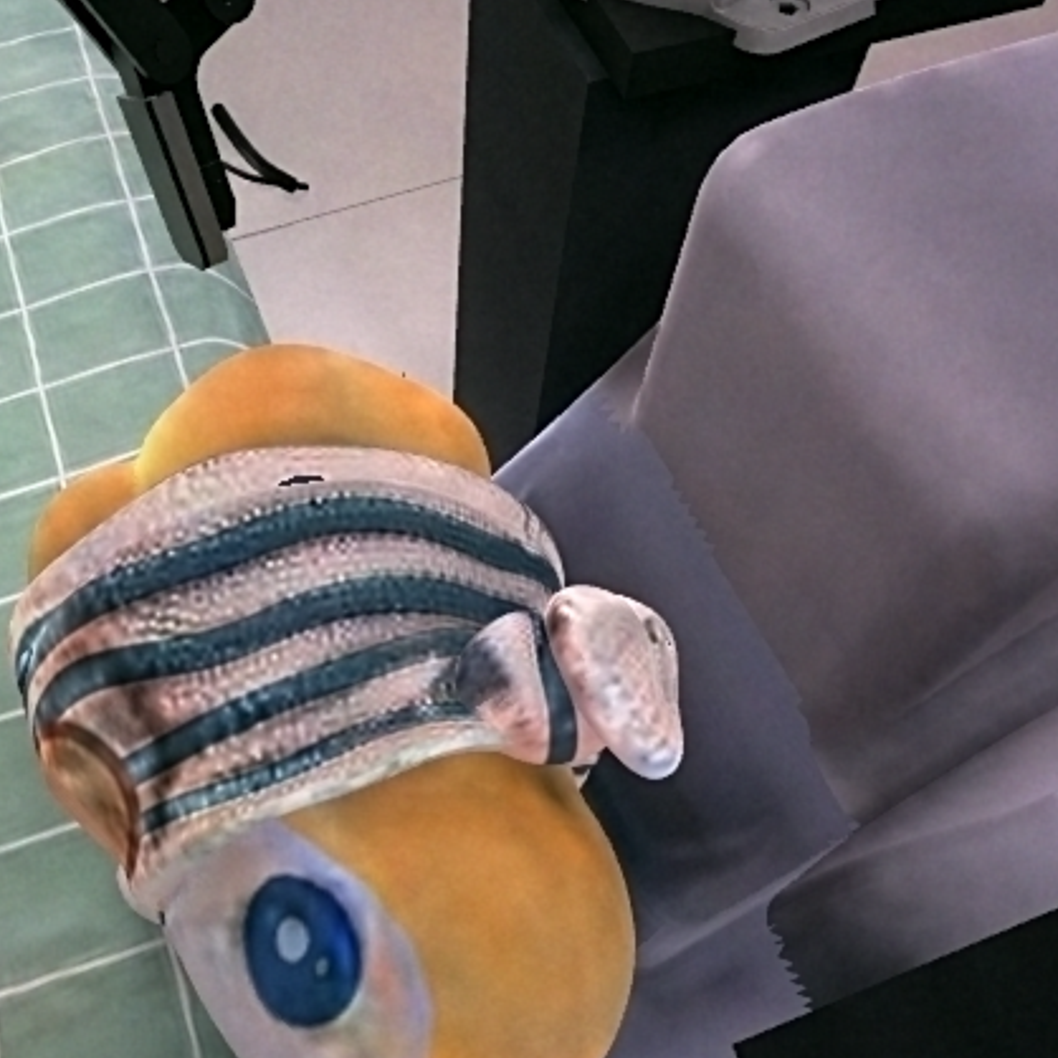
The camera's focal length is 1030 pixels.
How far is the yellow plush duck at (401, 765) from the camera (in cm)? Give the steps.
Actual size ≈ 12.1 cm
Edges: (129, 905), (668, 629)
Size in the image = √((668 - 129)² + (905 - 629)²) = 606 px
Depth = focal length · actual size / size in the image = 1030 · 12.1 / 606 = 20.6 cm
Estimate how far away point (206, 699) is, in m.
0.19
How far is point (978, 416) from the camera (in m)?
0.32
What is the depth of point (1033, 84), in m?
0.38
